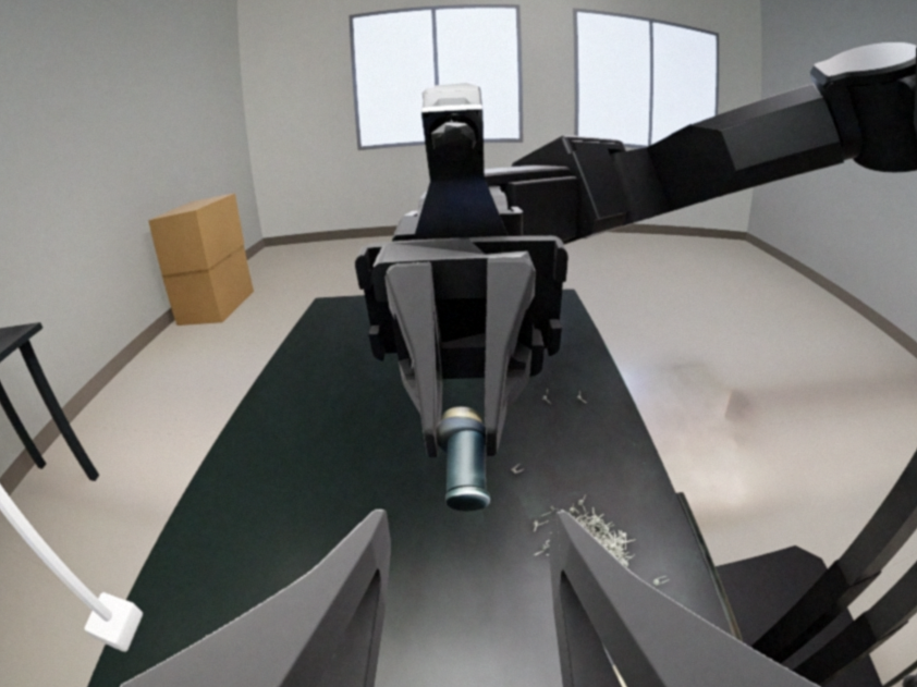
For alignment with the dark flat slab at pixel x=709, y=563, is a rightward move of the end effector required? -> yes
Is the spot at pixel x=438, y=182 positioned less than 29 centimeters from the arm's fingertips? -> yes
You're trying to reach the spot at pixel x=786, y=151. Move left or right? -> right
Up or down in the image to point at the spot at pixel x=786, y=151? -> up
How far am I from the spot at pixel x=461, y=232, measured at the fingertips (centimeters)? Digits only. -> 14.5
I want to know how far the dark flat slab is from the camera. Answer in centimeters. Digits only. -> 34.3
